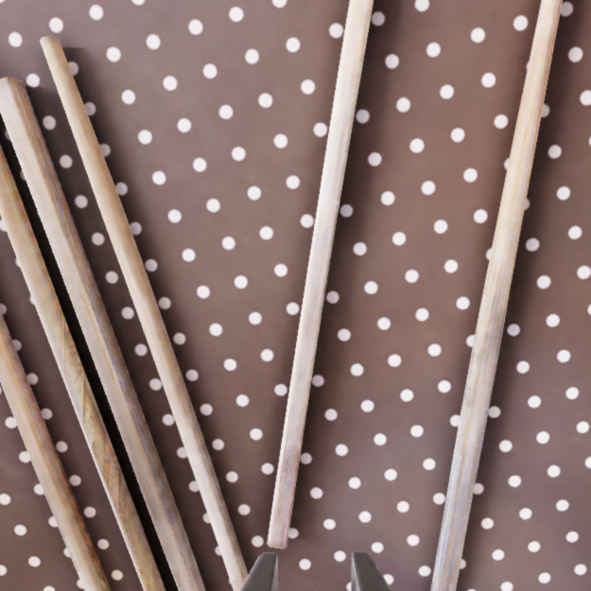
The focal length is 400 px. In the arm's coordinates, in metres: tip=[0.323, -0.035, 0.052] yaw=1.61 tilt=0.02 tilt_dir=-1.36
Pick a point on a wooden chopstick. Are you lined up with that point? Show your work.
Wooden chopstick: at (477, 380)
Going straight down, the gripper lands at: (316, 427)
Gap right in the picture ≈ 0.046 m
Gap up in the picture ≈ 0.018 m
Picture right, in the arm's axes = (cos(yaw), sin(yaw)) = (cos(1.61), sin(1.61)) = (-0.039, 0.999)
Picture up, in the arm's axes = (-sin(yaw), cos(yaw)) = (-0.999, -0.039)
Move = gap right × picture right + gap up × picture up = 0.046 × (-0.039, 0.999) + 0.018 × (-0.999, -0.039) = (-0.020, 0.045) m
Target = tip + move = (0.323, -0.035) + (-0.020, 0.045) = (0.303, 0.010) m
Distance to move = √((-0.020)² + 0.045²) = 0.049 m
Lined up (within 0.02 m)? 0.049 ≥ 0.02, so no
